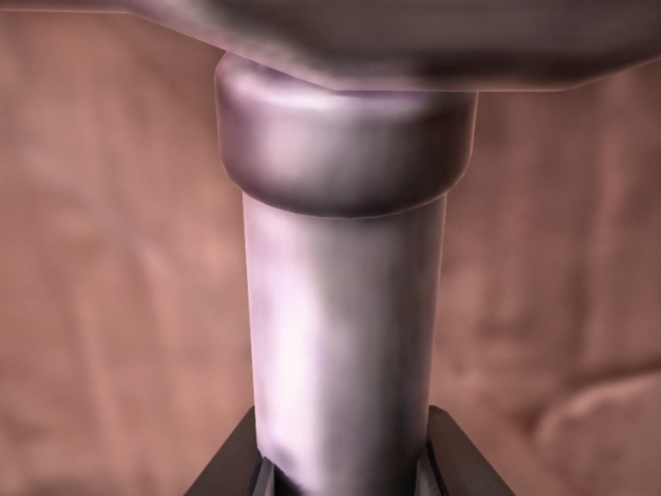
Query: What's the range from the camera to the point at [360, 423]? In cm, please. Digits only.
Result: 7.6
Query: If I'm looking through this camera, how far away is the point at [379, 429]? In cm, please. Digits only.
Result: 7.7
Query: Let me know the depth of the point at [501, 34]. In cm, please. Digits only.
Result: 5.2
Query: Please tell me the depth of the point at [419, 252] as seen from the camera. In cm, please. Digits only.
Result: 7.0
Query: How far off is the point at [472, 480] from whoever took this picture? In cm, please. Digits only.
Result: 8.0
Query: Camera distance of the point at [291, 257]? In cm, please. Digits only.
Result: 6.8
